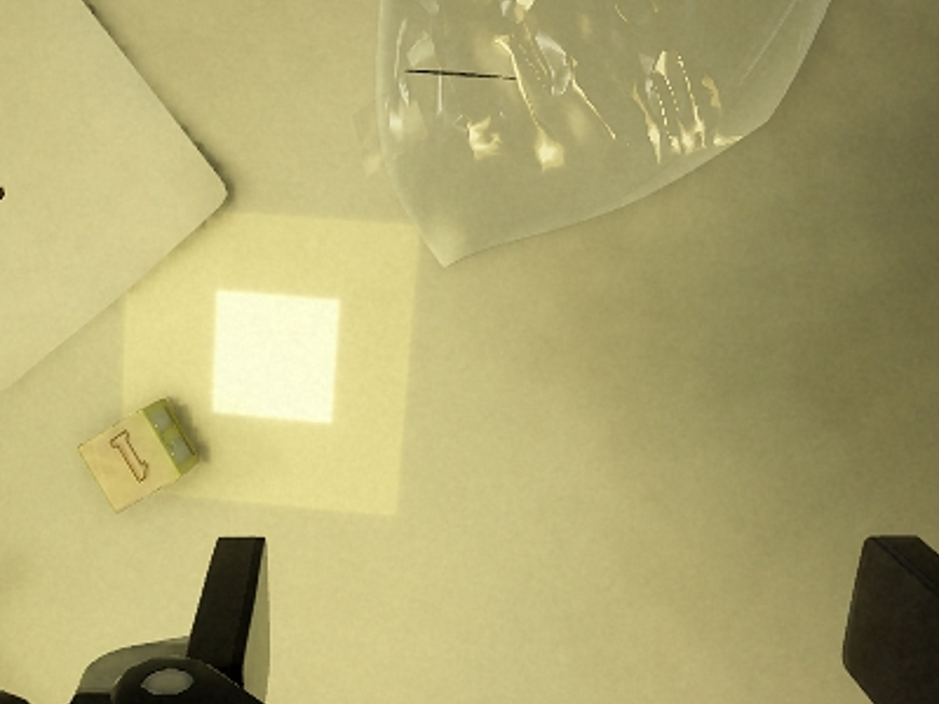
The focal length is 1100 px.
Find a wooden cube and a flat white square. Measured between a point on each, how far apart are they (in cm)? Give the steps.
Wooden cube: pixel (144, 454), depth ≈ 40.8 cm
Flat white square: pixel (22, 238), depth ≈ 42.4 cm
Offset across the image ≈ 9.8 cm
Depth offset = 42.4 - 40.8 = 1.6 cm
Total distance = √(offset across the image² + depth offset²) = √(9.8² + 1.6²) = 9.9 cm
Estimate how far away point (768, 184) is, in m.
0.392
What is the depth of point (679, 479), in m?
0.420
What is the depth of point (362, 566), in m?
0.441
